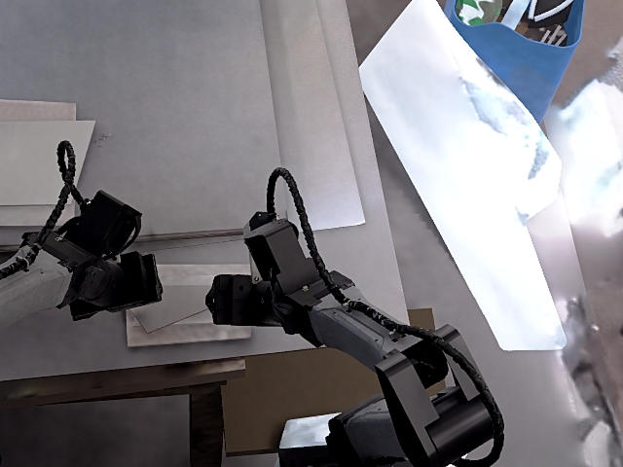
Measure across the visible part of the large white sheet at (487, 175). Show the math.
Actual span ≈ 71.0 cm
Endpoints: (401, 13), (547, 286)
Span in the image = √((547 − 401)² + (286 − 13)²) = 310 px
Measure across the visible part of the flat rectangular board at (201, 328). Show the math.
Actual span ≈ 16.8 cm
Endpoints: (126, 328), (250, 328)
Span in the image = 250 − 126 = 124 px
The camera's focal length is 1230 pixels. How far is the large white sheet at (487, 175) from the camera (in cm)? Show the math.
Depth = focal length × actual span ÷ span in the image = 1230 × 71.0 ÷ 310 = 281.7 cm
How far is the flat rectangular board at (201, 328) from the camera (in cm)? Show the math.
Depth = focal length × actual span ÷ span in the image = 1230 × 16.8 ÷ 124 = 166.6 cm
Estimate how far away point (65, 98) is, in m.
1.82
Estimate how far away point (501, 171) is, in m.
2.83
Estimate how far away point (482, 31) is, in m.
2.73
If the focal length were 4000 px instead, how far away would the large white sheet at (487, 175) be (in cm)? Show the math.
Depth = focal length × actual span ÷ span in the image = 4000 × 71.0 ÷ 310 = 916.1 cm
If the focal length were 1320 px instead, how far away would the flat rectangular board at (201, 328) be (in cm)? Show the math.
Depth = focal length × actual span ÷ span in the image = 1320 × 16.8 ÷ 124 = 178.8 cm
